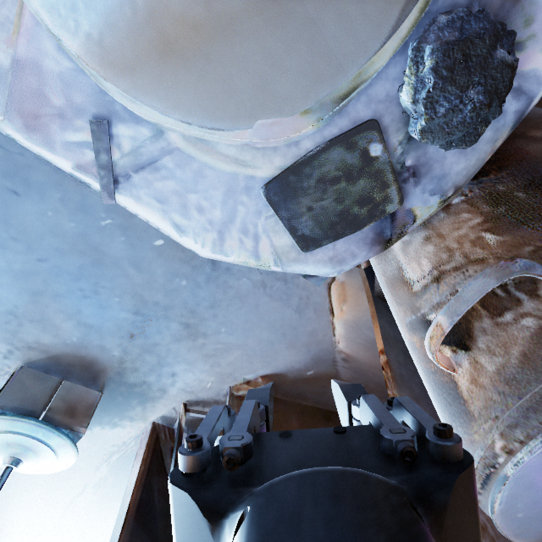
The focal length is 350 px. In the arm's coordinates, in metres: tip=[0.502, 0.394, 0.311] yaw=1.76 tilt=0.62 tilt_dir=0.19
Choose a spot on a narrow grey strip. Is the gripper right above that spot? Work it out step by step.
Narrow grey strip: at (107, 185)
Where the gripper would land: (285, 211)
Gap right in the image ~ -0.208 m
Gap up in the image ~ 0.049 m
Image right, in the arm's axes = (cos(yaw), sin(yaw)) = (cos(1.76), sin(1.76)) = (-0.188, 0.982)
Image up, in the arm's axes = (-sin(yaw), cos(yaw)) = (-0.982, -0.188)
Move = gap right * image right + gap up * image up = -0.208 * (-0.188, 0.982) + 0.049 * (-0.982, -0.188) = (-0.009, -0.213) m
Target = tip + move = (0.502, 0.394) + (-0.009, -0.213) = (0.493, 0.181) m
Length of the move = sqrt((-0.009)**2 + (-0.213)**2) = 0.213 m
Lined up (within 0.02 m)? 0.213 >= 0.02, so no
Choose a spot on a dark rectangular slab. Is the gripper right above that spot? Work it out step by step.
Dark rectangular slab: at (335, 174)
Where the gripper would land: (285, 211)
Gap right in the image ~ 0.062 m
Gap up in the image ~ 0.041 m
Image right, in the arm's axes = (cos(yaw), sin(yaw)) = (cos(1.76), sin(1.76)) = (-0.188, 0.982)
Image up, in the arm's axes = (-sin(yaw), cos(yaw)) = (-0.982, -0.188)
Move = gap right * image right + gap up * image up = 0.062 * (-0.188, 0.982) + 0.041 * (-0.982, -0.188) = (-0.052, 0.053) m
Target = tip + move = (0.502, 0.394) + (-0.052, 0.053) = (0.450, 0.447) m
Length of the move = sqrt((-0.052)**2 + 0.053**2) = 0.074 m
Lined up (within 0.02 m)? 0.074 >= 0.02, so no
